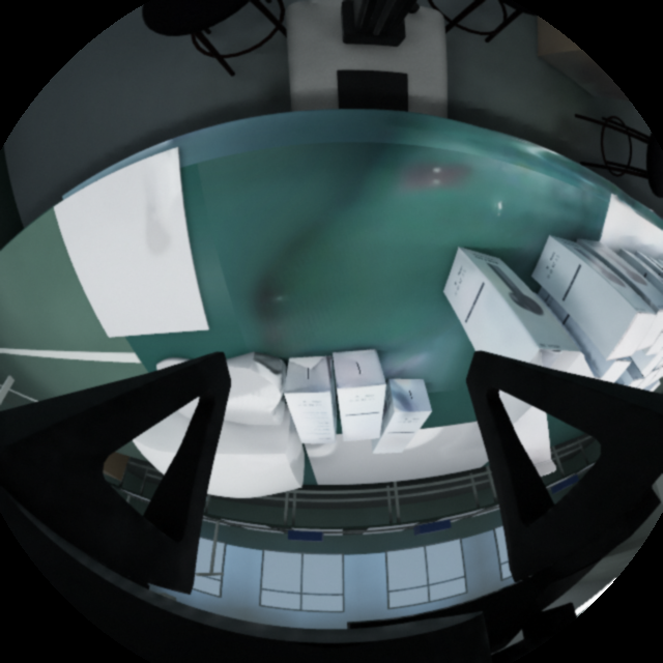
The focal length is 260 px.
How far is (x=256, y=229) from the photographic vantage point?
276 millimetres

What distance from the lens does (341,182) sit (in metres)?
0.243

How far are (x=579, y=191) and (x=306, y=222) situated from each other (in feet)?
1.278

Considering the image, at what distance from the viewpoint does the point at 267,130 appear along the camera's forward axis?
201 millimetres

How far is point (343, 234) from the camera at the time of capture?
0.283 metres

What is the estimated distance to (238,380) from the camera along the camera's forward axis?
0.399m

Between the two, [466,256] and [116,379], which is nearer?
[466,256]

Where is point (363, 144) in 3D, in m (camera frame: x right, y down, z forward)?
(0.032, -0.188, 0.214)

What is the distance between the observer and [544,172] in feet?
0.669

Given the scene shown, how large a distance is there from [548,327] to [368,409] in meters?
0.286

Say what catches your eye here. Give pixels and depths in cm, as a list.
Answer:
- white box [565, 276]: 23.6 cm

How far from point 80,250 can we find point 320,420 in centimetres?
49.7

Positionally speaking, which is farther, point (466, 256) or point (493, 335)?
point (466, 256)

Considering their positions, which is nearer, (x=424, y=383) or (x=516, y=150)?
(x=516, y=150)

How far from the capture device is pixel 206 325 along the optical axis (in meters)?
0.369

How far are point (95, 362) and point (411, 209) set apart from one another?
0.724 m

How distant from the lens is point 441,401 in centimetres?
51.3

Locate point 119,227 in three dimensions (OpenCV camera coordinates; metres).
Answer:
(-0.289, -0.142, 0.251)
